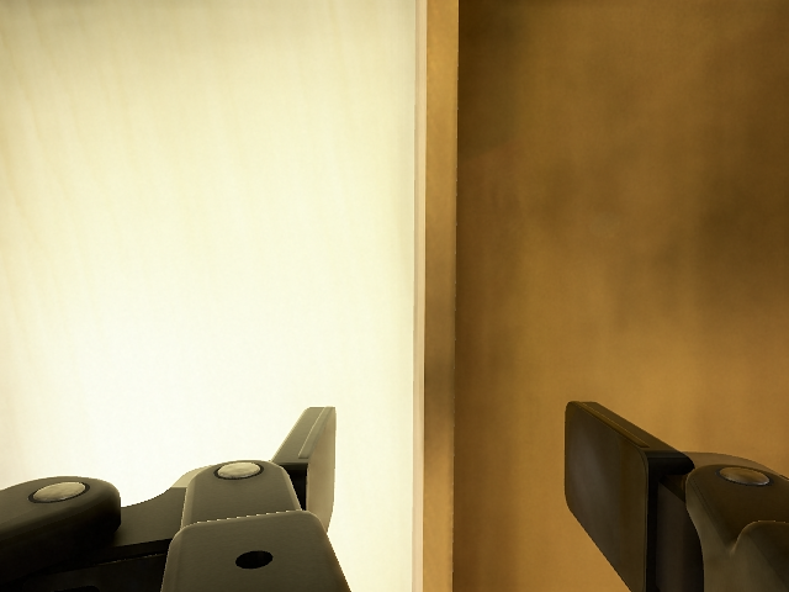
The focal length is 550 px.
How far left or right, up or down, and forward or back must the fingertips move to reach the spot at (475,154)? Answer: Travel 1.2 cm right, 7.3 cm up and 4.8 cm forward.
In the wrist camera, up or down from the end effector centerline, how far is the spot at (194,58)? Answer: Offset is 10.2 cm up.
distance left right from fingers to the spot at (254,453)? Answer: Close to 5.5 cm left.
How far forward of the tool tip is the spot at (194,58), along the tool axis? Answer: Close to 5.3 cm.
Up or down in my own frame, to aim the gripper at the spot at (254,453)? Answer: For pointing at the spot at (254,453), the required vertical shift in the gripper's frame is down.
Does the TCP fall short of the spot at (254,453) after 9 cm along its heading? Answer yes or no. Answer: no
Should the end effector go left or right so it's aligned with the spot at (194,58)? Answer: Going by the photo, left.
